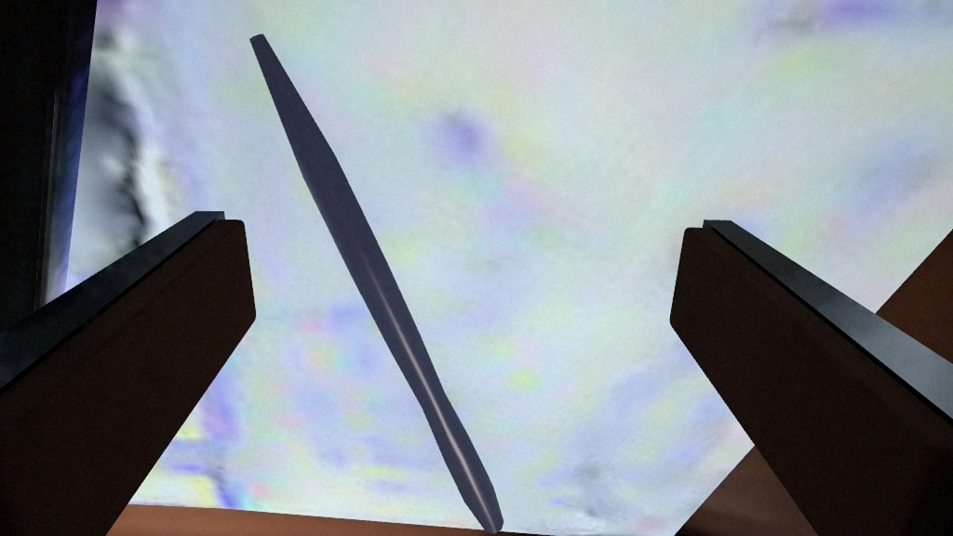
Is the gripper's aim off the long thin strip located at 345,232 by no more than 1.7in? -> Yes
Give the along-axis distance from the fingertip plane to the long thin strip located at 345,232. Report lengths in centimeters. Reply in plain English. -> Depth-wise, along the approach, the long thin strip located at 345,232 lies in front of the fingers by 1.0cm.
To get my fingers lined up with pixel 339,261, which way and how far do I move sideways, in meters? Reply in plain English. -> With respect to the gripper tips, the lateral displacement of pixel 339,261 is 0.022m to the left.
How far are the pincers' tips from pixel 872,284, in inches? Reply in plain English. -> Right now, pixel 872,284 is 3.0in from the gripper tips.
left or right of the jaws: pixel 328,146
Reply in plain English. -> Relative to the end effector, pixel 328,146 falls on the left.
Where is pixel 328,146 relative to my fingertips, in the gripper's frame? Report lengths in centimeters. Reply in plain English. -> The TCP reaches pixel 328,146 after a tool-frame translation of 1.9cm to the left, 1.6cm up and 0.8cm forward.
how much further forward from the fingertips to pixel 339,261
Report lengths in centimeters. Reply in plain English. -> The fingertips would draw even with pixel 339,261 after a forward move of 2.0cm.
